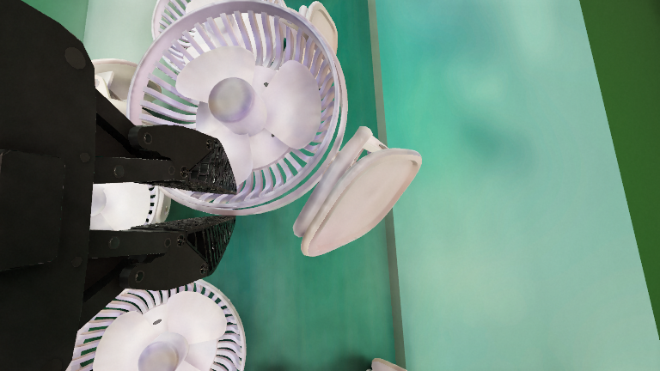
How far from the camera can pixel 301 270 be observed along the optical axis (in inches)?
13.59

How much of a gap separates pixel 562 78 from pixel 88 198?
0.640m

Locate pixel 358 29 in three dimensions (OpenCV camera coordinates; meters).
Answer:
(0.043, -0.231, 0.427)

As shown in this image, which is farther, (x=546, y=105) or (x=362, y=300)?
(x=546, y=105)

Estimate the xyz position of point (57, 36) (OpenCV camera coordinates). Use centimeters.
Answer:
(-5.7, -3.1, 6.0)

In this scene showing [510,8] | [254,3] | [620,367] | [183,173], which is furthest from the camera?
[510,8]

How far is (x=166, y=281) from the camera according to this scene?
0.376ft

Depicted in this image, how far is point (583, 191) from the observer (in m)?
0.449

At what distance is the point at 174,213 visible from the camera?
0.330 metres

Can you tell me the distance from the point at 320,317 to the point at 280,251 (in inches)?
3.58

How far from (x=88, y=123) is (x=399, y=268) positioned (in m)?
0.355

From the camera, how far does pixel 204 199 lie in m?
0.194

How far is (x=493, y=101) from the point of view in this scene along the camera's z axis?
0.448 meters

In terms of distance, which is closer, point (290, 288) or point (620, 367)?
point (290, 288)

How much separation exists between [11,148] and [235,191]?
13.8 cm

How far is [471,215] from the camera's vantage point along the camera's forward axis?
402mm

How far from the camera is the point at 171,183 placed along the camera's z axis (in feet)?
0.424

